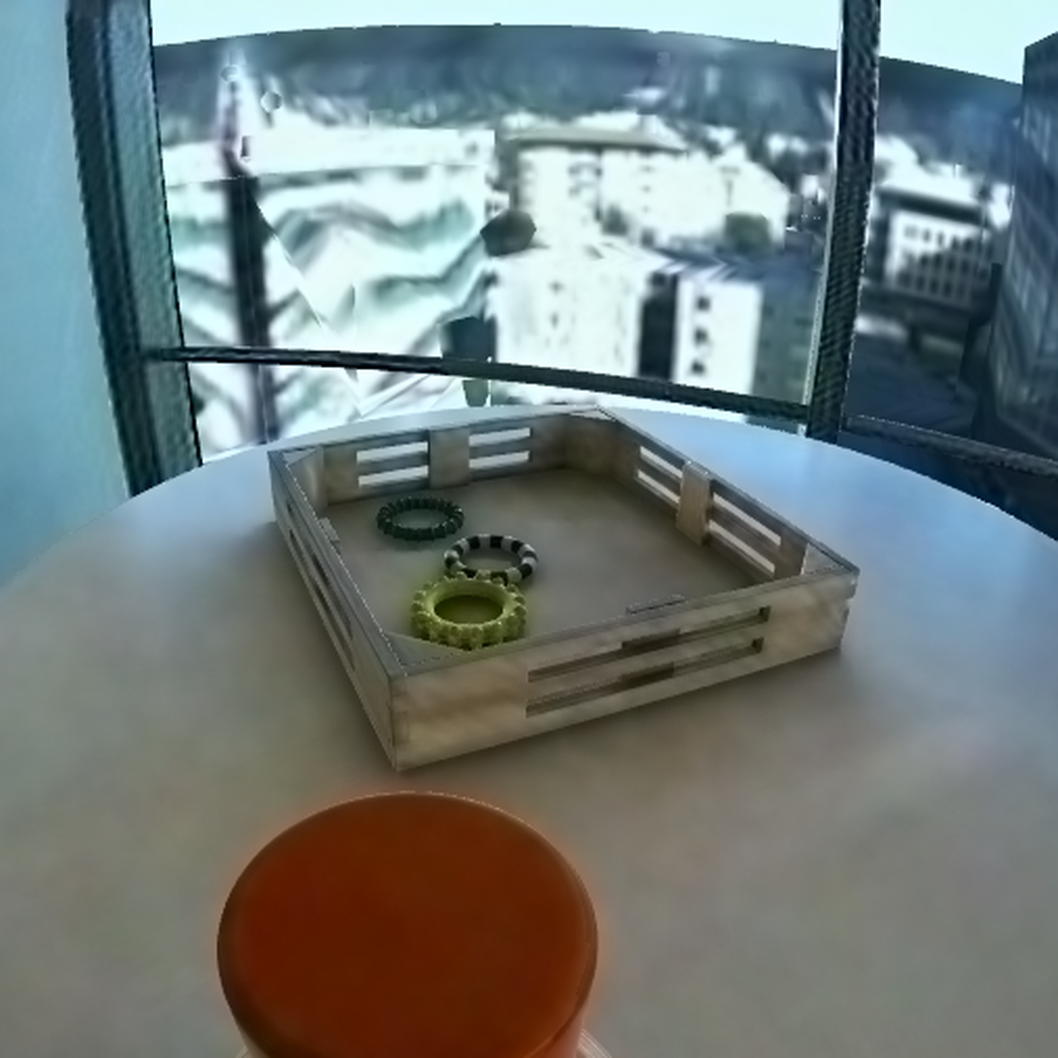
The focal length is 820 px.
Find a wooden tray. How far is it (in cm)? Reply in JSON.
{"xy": [612, 545], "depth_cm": 55.3}
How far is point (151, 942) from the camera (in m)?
0.294
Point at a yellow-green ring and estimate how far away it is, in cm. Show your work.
Location: (447, 633)
Endpoints: (411, 610), (525, 610)
Size in the image = 525 − 411 = 114 px
Actual size ≈ 6.5 cm
Distance from the camera = focal length × actual size ÷ size in the image = 820 × 6.5 ÷ 114 = 46.8 cm
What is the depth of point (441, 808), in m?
0.092
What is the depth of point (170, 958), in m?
0.288
